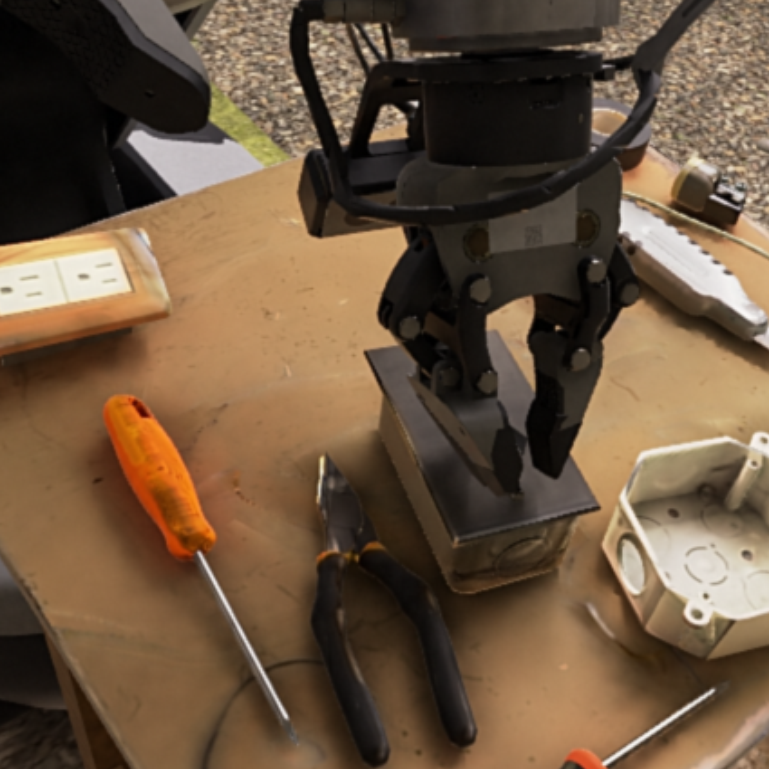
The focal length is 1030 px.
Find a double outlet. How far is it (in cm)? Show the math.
Pixel: (104, 295)
Edge pixels: (47, 240), (63, 350)
Apparent span = sqrt((63 - 47)^2 + (350 - 240)^2) = 111 px
Real span: about 5.7 cm
Distance = focal length * real span / apparent span = 1030 * 5.7 / 111 = 52.9 cm
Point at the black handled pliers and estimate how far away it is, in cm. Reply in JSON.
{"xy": [364, 717], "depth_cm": 38.4}
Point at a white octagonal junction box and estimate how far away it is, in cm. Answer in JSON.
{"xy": [695, 527], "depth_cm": 47.8}
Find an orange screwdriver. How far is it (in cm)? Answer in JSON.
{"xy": [149, 467], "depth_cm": 43.3}
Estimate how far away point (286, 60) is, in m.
2.126
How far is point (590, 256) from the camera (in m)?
0.360
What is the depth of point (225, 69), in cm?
207.3
